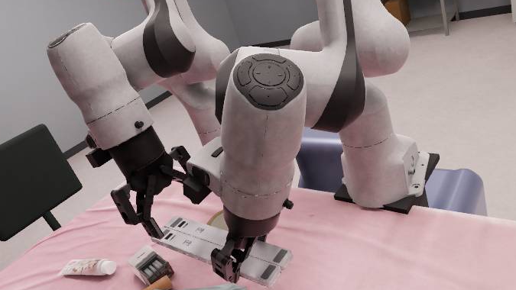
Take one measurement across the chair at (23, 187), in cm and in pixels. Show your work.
Real span ≈ 35.5 cm
Opposite edges: (1, 144), (39, 217)
Apparent span = sqrt((39 - 1)^2 + (217 - 144)^2) = 82 px
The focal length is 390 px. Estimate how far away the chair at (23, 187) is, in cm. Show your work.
Depth = focal length * real span / apparent span = 390 * 35.5 / 82 = 168.8 cm
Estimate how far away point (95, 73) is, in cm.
54.1
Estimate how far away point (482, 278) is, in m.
0.60
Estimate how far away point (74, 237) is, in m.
1.10
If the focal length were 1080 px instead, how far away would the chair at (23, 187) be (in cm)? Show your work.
Depth = focal length * real span / apparent span = 1080 * 35.5 / 82 = 467.6 cm
